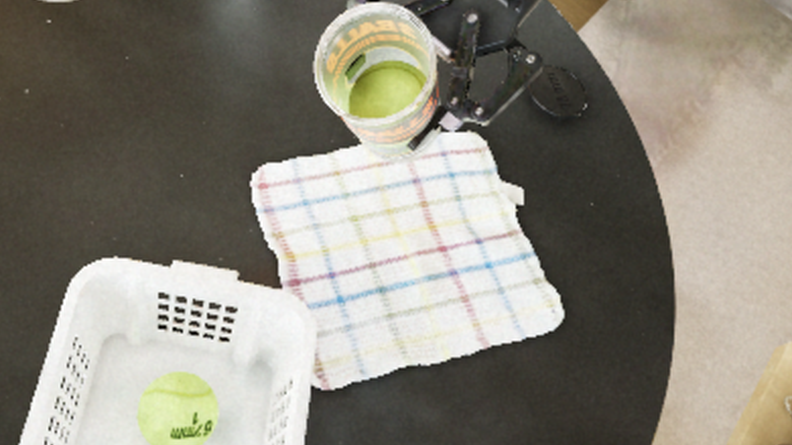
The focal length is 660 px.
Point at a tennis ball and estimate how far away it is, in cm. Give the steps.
Pixel: (171, 407)
Endpoints: (138, 413), (219, 413)
Size in pixels = 219 - 138 = 81 px
Real size ≈ 6.4 cm
Depth = focal length × real size / size in pixels = 660 × 6.4 / 81 = 52.1 cm
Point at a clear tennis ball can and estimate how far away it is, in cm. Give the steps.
Pixel: (386, 23)
Endpoints: (317, 82), (438, 82)
Size in pixels = 438 - 317 = 121 px
Real size ≈ 7.5 cm
Depth = focal length × real size / size in pixels = 660 × 7.5 / 121 = 40.9 cm
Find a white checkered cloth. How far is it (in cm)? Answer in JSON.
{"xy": [423, 301], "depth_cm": 66.9}
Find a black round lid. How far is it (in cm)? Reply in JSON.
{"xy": [561, 90], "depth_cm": 82.8}
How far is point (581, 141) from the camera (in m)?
0.808
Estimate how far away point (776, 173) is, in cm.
190.1
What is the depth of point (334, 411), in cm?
61.2
